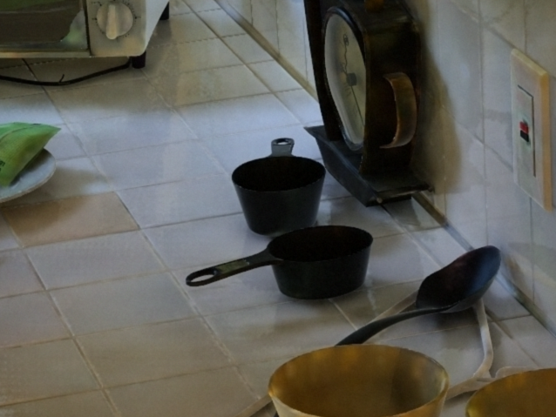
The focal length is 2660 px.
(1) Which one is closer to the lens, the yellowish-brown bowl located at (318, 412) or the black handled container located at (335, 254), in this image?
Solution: The yellowish-brown bowl.
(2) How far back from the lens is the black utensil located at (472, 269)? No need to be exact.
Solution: 7 feet.
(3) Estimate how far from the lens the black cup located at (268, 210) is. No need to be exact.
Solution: 8 feet.
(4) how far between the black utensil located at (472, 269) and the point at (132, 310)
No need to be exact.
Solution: 1 foot.
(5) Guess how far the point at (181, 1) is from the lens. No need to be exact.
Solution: 10 feet.
